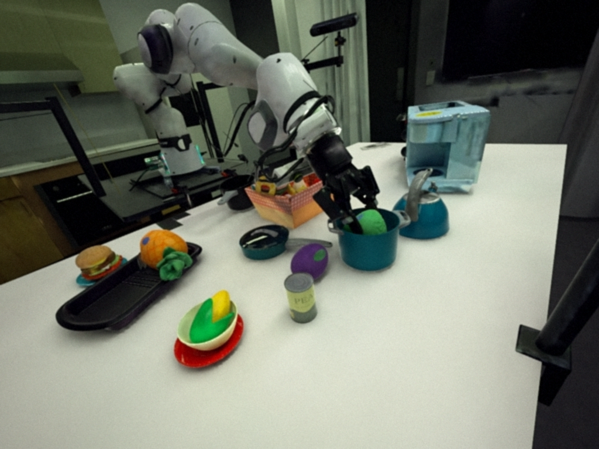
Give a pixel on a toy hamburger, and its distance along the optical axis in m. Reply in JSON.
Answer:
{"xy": [105, 263], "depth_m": 0.542}

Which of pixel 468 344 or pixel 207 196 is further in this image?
pixel 207 196

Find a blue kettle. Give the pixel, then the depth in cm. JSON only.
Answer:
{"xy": [430, 224], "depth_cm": 50.8}

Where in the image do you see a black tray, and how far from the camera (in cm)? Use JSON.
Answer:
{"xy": [116, 301], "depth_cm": 47.4}

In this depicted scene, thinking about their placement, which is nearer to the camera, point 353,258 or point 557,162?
point 353,258

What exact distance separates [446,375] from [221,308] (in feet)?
0.94

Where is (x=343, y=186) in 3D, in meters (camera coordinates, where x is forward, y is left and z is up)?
(0.435, -0.076, 0.066)

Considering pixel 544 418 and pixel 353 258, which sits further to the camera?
pixel 544 418

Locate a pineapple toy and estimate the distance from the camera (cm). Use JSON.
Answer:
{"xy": [155, 246], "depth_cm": 50.0}

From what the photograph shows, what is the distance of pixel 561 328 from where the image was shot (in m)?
0.26

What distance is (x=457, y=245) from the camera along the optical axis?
0.49 metres

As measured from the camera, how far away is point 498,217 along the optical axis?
0.56 metres

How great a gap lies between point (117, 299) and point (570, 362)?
0.67 m

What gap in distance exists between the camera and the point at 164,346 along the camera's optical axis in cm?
36.9

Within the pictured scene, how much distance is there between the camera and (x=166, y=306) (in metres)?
0.45

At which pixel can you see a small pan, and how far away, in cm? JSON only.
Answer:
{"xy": [294, 244], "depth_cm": 53.2}

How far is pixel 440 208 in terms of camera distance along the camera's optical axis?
0.51 metres

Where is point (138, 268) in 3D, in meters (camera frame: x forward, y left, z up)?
(0.561, 0.360, -0.099)

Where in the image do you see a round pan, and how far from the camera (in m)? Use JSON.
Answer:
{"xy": [254, 238], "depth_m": 0.553}

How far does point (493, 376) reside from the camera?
0.899 ft

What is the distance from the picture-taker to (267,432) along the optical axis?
256 mm

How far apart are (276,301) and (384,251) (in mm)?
201

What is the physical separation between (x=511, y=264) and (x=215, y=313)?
0.48m
